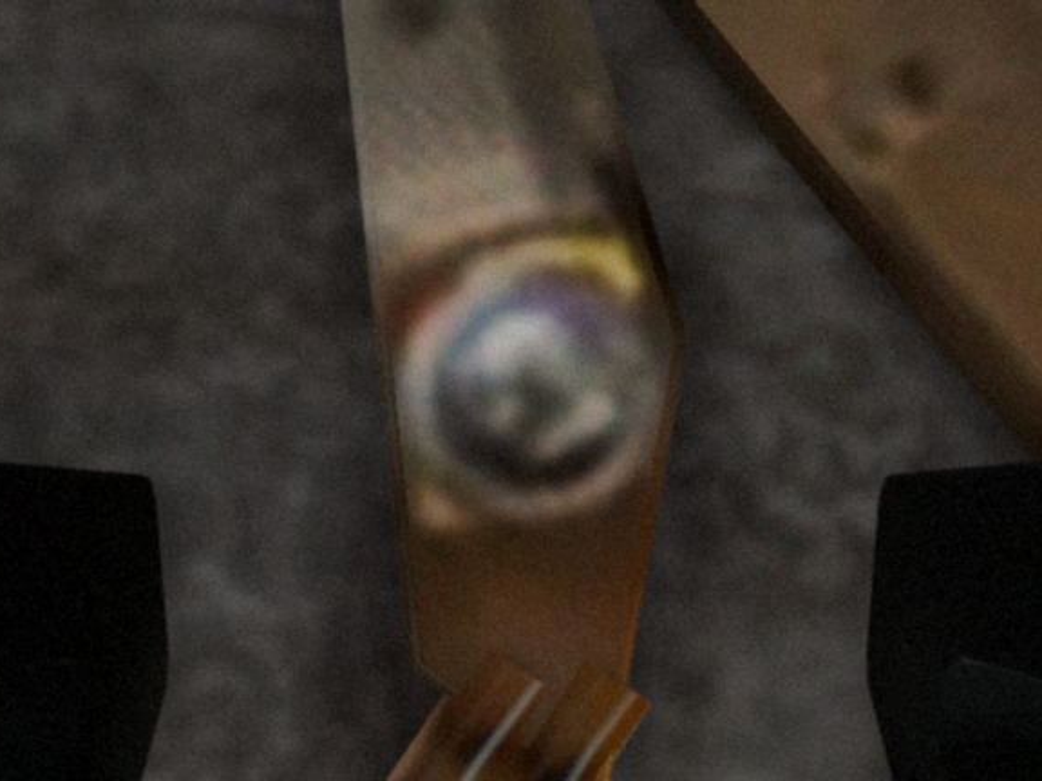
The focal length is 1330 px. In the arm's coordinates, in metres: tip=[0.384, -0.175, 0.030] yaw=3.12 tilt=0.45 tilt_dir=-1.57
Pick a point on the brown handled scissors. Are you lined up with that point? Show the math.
Brown handled scissors: at (498, 503)
Where the gripper would land: (518, 577)
Gap right in the picture ≈ -0.002 m
Gap up in the picture ≈ 0.005 m
Picture right, in the arm's axes = (cos(yaw), sin(yaw)) = (cos(3.12), sin(3.12)) = (-1.000, 0.022)
Picture up, in the arm's axes = (-sin(yaw), cos(yaw)) = (-0.022, -1.000)
Move = gap right · picture right + gap up · picture up = -0.002 · (-1.000, 0.022) + 0.005 · (-0.022, -1.000) = (0.002, -0.005) m
Goal = tip + move = (0.384, -0.175) + (0.002, -0.005) = (0.386, -0.180) m
Distance to move = √(0.002² + (-0.005)²) = 0.005 m
Lined up (within 0.02 m)? 0.005 < 0.02, so yes
